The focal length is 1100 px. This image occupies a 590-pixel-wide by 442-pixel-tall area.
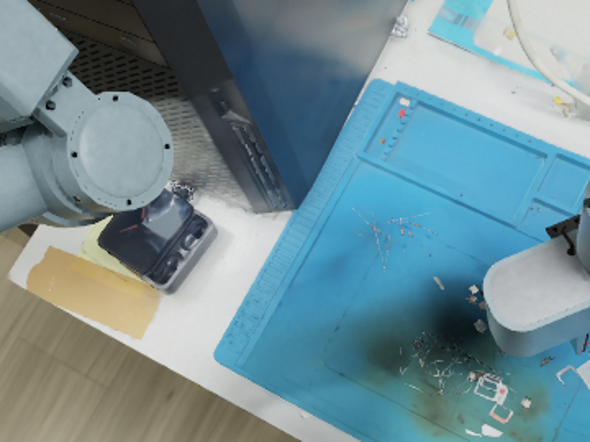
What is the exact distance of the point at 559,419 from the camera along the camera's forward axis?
2.870 ft

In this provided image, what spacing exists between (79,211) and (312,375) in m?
0.361

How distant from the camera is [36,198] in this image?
2.034 ft

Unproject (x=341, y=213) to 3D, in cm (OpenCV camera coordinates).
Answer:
(4.1, -0.6, 96.8)

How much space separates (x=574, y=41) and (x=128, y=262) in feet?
1.439

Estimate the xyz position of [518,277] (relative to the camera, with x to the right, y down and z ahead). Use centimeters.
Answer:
(13.9, 3.5, 68.5)

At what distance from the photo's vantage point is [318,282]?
950 mm

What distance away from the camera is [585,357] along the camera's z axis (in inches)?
34.94

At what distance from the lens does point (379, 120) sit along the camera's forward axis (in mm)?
980

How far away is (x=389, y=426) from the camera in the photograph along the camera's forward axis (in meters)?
0.897

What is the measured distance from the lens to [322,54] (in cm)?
86.9

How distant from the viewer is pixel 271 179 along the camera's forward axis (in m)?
0.907

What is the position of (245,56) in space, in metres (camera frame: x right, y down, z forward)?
(-0.033, -0.110, 0.739)

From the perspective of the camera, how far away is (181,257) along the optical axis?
97.1 centimetres
